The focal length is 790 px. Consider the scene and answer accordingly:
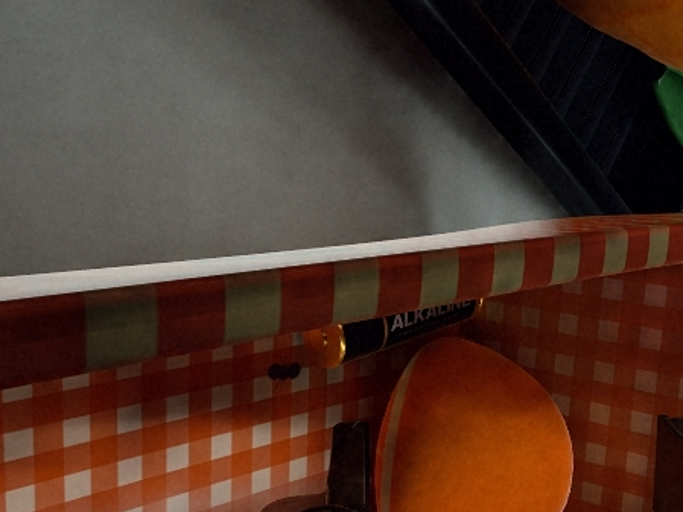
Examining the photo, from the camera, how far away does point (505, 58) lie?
181mm

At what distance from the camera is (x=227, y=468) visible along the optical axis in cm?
17.5

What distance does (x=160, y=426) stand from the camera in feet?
0.533

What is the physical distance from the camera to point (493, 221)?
0.236 m

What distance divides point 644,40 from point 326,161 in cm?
8.1

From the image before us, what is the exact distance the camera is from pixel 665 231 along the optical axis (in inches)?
4.02

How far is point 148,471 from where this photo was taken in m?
0.162

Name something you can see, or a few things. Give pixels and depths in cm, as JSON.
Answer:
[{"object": "plush orange", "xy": [498, 480], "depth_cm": 16.0}]

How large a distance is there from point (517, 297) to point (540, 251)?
0.124 m

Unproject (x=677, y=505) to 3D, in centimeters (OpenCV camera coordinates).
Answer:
(6.6, 4.9, 15.1)

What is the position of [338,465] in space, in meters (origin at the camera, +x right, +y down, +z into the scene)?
(0.000, 0.038, 0.141)

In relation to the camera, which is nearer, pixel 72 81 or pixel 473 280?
pixel 473 280

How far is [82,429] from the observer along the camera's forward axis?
15.2 cm

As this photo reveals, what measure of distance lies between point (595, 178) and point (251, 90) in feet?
0.322

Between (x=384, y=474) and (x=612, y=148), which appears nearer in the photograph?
(x=384, y=474)

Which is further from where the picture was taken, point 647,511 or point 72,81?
point 647,511

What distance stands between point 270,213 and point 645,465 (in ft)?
0.363

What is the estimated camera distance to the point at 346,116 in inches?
7.60
